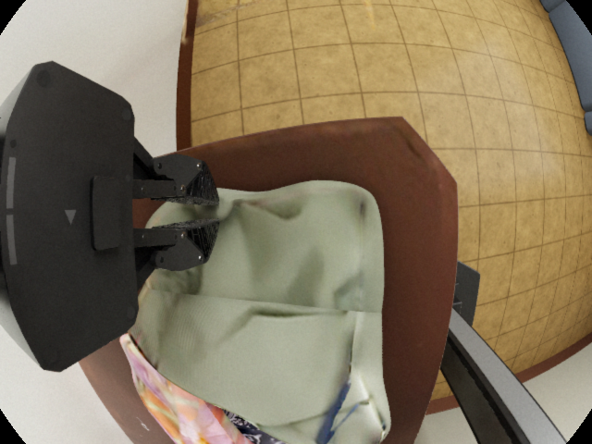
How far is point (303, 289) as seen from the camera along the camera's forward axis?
20.3 cm

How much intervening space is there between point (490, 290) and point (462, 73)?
1202 mm

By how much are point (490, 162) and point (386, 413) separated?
1.29 metres

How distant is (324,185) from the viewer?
0.679 ft

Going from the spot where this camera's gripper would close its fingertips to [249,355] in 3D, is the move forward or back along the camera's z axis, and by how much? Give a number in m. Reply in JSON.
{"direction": "back", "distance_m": 0.024}

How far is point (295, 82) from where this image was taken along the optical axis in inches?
39.64

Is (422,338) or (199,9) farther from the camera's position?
(199,9)

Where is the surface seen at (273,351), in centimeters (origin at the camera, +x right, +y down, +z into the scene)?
(-1.8, 10.4, 17.5)

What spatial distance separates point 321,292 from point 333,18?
1342 mm

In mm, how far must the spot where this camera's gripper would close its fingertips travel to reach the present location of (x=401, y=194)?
181

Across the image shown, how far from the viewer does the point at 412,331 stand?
0.25 meters

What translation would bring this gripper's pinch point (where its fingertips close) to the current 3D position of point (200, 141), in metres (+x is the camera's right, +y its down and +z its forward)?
(-0.413, -0.394, 0.905)

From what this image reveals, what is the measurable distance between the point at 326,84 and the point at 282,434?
46.65 inches

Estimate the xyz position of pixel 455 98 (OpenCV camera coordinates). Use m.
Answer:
(0.800, -0.619, 0.912)

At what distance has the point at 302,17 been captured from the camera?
0.94m

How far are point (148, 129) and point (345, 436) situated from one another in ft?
3.46

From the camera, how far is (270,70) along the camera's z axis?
1.01 m

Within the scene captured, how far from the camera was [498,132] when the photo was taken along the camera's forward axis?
899 millimetres

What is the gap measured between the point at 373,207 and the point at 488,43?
1605mm

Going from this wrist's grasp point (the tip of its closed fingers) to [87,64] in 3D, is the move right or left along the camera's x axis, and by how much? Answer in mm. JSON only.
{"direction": "left", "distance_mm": 574}

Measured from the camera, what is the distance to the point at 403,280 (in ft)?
0.79

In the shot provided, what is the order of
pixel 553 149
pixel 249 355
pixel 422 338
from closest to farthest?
pixel 249 355 < pixel 422 338 < pixel 553 149

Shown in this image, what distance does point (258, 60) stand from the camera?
3.308ft

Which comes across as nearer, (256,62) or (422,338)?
(422,338)

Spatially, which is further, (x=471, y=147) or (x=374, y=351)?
(x=471, y=147)

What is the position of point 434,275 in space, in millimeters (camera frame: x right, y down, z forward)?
(155, 60, 235)

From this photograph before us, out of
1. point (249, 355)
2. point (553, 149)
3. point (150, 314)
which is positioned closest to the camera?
point (249, 355)
